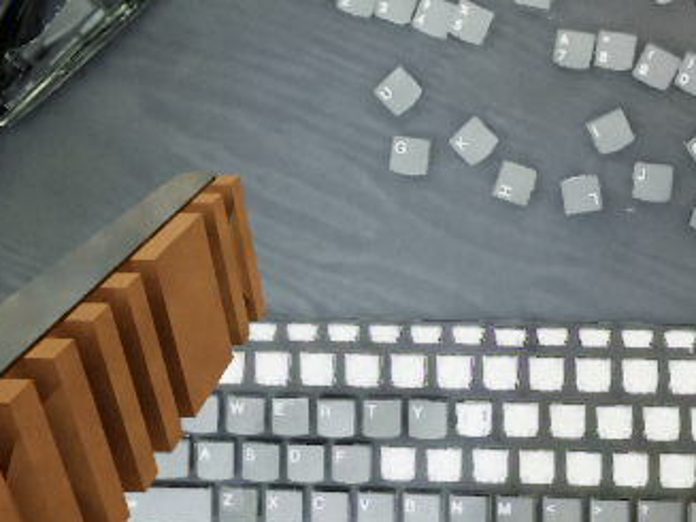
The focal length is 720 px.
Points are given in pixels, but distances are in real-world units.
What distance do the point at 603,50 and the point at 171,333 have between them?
0.808 ft

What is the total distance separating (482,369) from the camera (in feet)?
0.976

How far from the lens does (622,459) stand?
0.284m

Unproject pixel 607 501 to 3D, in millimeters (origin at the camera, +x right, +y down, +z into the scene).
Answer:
(106, 97, 287)

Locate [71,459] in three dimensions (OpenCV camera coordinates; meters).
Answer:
(-0.017, 0.013, 0.057)

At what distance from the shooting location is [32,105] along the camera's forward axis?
33.7 cm

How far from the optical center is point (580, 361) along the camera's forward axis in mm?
284

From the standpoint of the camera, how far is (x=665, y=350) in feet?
0.899

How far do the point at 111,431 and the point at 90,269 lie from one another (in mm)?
12

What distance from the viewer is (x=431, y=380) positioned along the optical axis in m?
0.304

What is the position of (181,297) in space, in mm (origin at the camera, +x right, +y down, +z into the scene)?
(-13, 3, 67)

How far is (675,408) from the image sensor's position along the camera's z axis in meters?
0.275

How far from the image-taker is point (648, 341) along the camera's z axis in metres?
0.275

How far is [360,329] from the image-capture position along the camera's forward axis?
1.018 feet
